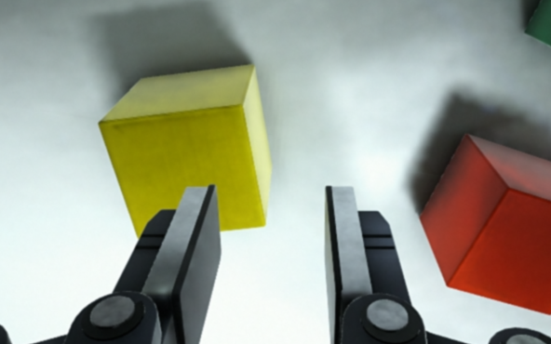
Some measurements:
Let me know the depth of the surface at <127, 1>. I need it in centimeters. Roughly 18.8cm from the viewpoint.
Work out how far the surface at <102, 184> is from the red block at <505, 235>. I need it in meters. That's roughly 0.179m.
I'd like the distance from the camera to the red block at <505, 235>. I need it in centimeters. 17.5cm.
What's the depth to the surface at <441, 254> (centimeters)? 19.9cm, roughly.
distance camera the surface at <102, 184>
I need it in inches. About 9.0in.
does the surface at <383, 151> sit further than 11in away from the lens no
